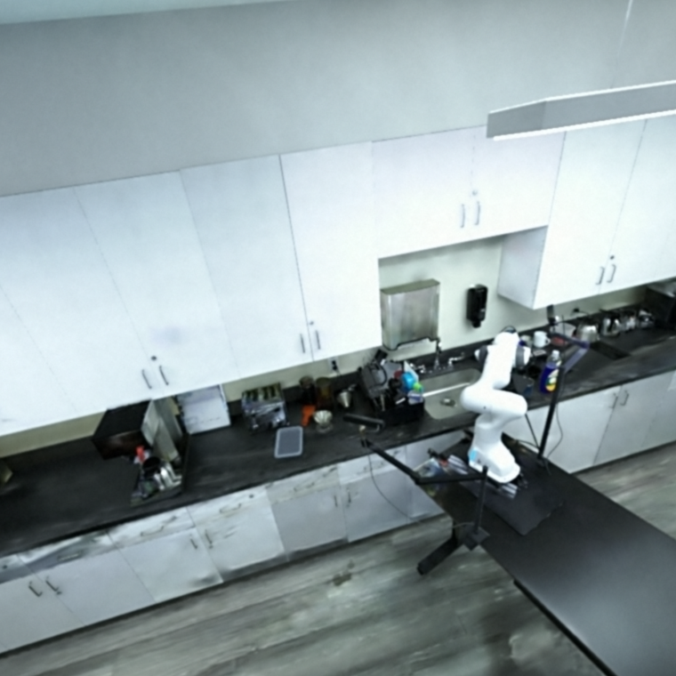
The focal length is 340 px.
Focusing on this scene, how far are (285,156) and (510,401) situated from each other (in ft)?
4.48

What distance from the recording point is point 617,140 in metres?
1.77

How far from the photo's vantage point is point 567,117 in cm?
58.4

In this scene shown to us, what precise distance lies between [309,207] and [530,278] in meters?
1.40

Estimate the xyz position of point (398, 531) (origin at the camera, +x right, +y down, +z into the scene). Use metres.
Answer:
(0.393, 1.324, 2.303)

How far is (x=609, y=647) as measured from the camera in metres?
1.08

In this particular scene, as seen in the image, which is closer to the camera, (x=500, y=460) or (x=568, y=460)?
(x=500, y=460)

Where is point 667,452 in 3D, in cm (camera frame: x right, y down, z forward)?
(247.0, 87.4, 269.9)

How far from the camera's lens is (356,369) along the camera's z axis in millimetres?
2336

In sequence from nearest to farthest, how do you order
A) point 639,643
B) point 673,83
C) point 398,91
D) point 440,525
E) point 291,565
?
point 673,83, point 639,643, point 398,91, point 291,565, point 440,525

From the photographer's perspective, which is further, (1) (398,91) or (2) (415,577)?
(2) (415,577)

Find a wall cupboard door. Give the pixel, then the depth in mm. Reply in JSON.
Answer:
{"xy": [345, 291], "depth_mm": 1708}

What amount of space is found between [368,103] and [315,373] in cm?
149.0

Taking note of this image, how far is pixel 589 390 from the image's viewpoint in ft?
6.92

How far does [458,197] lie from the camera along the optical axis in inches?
65.61

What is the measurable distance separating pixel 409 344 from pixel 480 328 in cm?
65.5

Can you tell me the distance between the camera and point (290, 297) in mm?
1639

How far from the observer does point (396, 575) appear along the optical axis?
2063 mm

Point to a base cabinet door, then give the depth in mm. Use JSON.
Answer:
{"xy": [246, 535], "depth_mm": 1869}
